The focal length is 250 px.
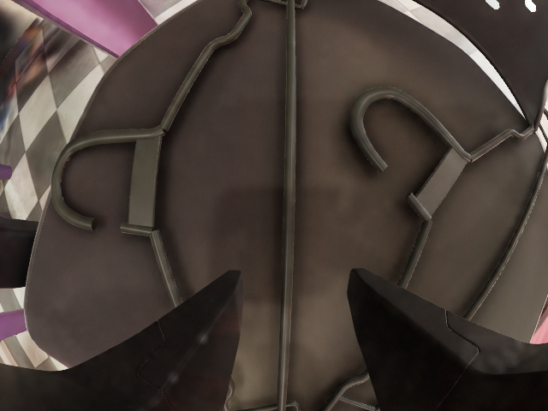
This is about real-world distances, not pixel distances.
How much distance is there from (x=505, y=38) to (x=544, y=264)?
7.87 inches

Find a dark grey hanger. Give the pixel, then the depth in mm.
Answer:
[424, 205], 137 mm

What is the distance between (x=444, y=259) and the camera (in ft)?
0.47

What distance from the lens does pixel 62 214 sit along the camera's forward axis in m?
0.12

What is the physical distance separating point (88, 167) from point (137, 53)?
0.291ft

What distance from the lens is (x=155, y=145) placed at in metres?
0.13

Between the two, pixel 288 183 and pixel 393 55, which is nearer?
pixel 288 183

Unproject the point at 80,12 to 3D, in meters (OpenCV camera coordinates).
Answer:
(-0.209, -0.209, 0.156)

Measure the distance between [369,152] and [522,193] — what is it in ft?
0.51

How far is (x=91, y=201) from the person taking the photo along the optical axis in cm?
13.4

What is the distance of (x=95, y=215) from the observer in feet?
0.44

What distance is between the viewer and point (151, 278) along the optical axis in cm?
13.7

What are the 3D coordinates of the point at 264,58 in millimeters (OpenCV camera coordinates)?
(-7, -101, 153)

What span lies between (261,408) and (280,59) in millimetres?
233

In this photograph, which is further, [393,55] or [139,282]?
[393,55]

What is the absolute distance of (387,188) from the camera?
0.492 feet

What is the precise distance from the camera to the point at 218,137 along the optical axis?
148 mm
